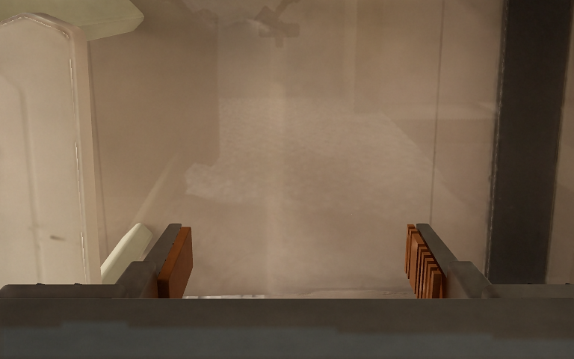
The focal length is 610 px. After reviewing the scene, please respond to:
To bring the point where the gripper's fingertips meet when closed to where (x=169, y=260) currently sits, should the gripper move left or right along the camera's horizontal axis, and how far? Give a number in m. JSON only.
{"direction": "left", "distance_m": 0.036}

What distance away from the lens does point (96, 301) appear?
11.0 centimetres

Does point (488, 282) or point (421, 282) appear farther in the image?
point (421, 282)

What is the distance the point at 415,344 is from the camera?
96mm

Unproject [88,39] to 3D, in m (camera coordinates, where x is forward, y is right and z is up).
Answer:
(0.815, -0.267, 0.188)

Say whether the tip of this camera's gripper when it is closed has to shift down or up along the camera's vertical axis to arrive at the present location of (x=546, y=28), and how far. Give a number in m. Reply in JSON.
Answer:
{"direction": "up", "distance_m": 0.288}

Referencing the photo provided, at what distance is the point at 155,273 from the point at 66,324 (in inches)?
2.05

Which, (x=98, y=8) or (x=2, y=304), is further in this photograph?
(x=98, y=8)

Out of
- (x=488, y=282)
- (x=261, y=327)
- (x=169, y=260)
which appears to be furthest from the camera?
(x=169, y=260)

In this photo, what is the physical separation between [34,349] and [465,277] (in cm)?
9.6

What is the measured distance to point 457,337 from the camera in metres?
0.098

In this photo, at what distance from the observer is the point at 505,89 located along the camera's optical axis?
1.102m

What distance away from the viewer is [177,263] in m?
0.168

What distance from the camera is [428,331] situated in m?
0.100

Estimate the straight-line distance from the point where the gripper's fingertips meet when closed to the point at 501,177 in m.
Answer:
1.035

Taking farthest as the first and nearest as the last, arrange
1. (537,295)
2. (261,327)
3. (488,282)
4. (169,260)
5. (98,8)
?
(98,8), (169,260), (488,282), (537,295), (261,327)

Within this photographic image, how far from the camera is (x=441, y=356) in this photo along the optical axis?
3.67 inches

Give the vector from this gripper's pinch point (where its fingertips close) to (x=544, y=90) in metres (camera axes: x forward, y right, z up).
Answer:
(0.909, 0.465, 0.184)

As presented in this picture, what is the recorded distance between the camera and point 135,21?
1.003 meters

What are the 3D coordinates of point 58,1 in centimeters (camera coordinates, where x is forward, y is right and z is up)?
(72.4, -27.3, 21.3)

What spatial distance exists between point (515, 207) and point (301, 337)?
1.152 meters

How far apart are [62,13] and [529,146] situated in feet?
2.766

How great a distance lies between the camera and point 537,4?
106.3 centimetres

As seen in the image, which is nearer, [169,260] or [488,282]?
[488,282]

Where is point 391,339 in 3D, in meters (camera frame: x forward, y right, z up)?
(0.098, 0.017, -0.026)

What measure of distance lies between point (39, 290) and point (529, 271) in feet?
3.977

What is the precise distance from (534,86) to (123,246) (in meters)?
0.785
